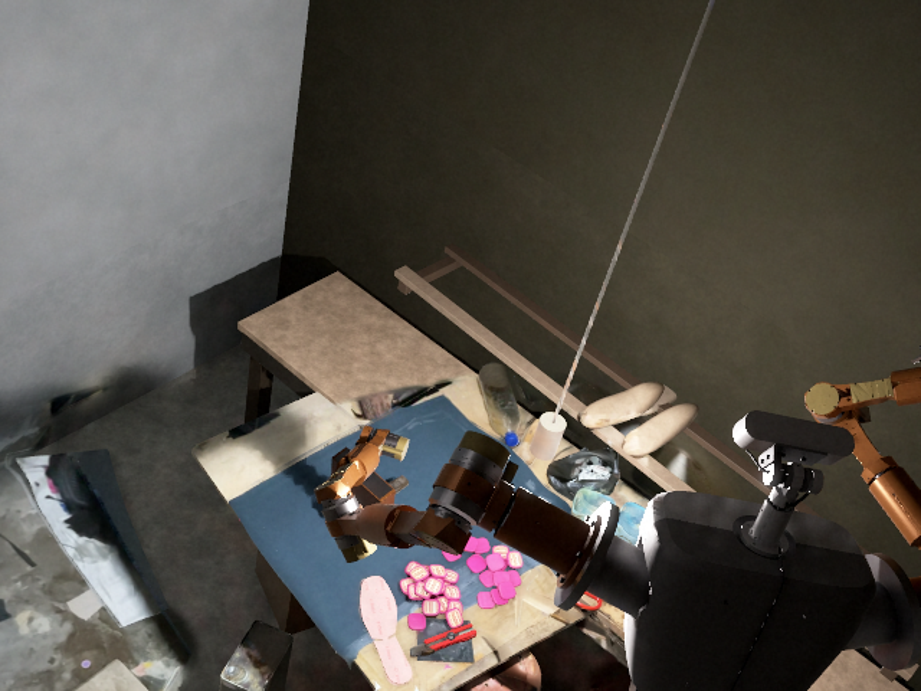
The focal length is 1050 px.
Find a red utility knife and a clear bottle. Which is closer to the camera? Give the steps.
Red utility knife: at (454, 638), depth ≈ 221.6 cm
Clear bottle: at (500, 398), depth ≈ 270.0 cm
Comparison: 221.6 < 270.0
Closer to the camera: red utility knife
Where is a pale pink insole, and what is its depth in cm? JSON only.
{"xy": [376, 612], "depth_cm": 224.1}
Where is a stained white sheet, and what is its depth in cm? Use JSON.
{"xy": [101, 526], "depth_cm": 284.7}
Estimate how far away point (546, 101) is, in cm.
243.1
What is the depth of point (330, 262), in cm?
322.1
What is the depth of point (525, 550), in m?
1.47
